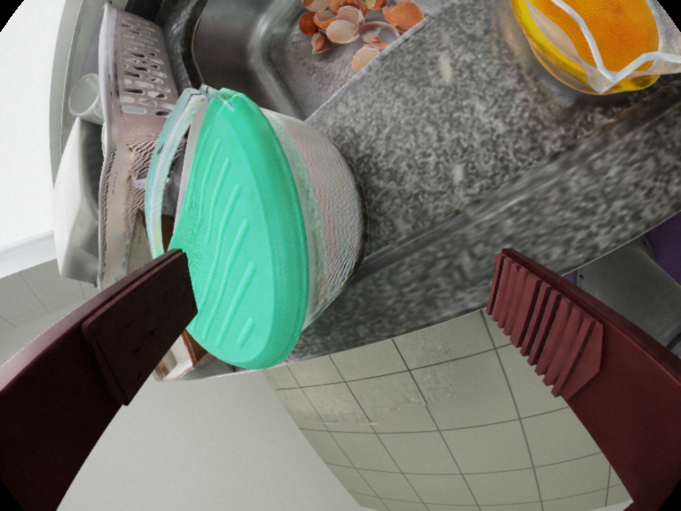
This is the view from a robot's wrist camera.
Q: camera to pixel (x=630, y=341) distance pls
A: ~0.028 m
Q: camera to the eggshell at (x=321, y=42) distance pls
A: ~0.309 m
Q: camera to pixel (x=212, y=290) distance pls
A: ~0.142 m
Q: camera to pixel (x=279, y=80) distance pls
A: ~0.388 m
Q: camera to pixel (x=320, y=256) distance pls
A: ~0.127 m
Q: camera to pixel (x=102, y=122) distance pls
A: ~0.335 m
